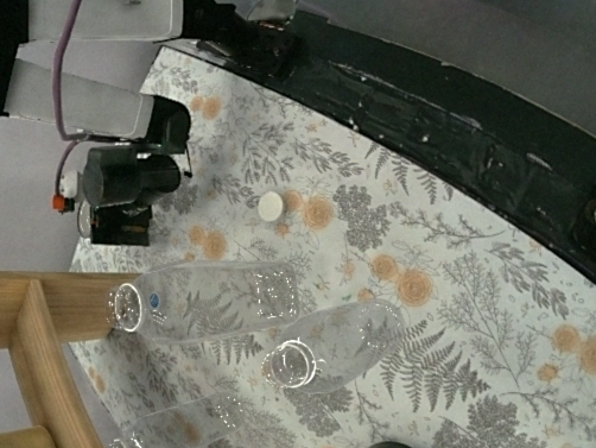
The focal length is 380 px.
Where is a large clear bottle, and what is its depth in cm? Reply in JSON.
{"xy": [192, 302], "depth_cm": 31.1}
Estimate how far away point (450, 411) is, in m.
0.35
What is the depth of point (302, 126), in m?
0.48
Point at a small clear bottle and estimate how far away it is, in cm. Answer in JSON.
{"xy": [186, 430], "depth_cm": 40.0}
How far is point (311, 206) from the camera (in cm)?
46.3
